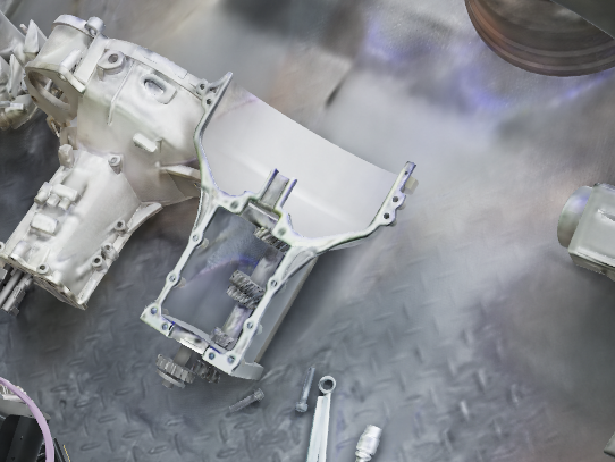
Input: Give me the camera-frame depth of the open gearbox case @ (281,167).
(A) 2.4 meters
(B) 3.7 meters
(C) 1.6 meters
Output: (C) 1.6 meters
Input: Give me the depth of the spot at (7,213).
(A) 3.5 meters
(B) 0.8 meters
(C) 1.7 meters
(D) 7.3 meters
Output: (C) 1.7 meters
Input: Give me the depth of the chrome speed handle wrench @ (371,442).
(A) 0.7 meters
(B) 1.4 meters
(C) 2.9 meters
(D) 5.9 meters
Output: (B) 1.4 meters
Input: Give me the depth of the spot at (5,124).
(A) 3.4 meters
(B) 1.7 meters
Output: (B) 1.7 meters
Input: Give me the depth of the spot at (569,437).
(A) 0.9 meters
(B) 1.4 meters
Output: (B) 1.4 meters
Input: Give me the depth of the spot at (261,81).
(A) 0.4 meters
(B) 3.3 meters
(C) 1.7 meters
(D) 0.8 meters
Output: (C) 1.7 meters
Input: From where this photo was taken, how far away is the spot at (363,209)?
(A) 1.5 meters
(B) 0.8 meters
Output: (A) 1.5 meters
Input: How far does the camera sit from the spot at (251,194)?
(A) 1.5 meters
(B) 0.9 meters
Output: (A) 1.5 meters
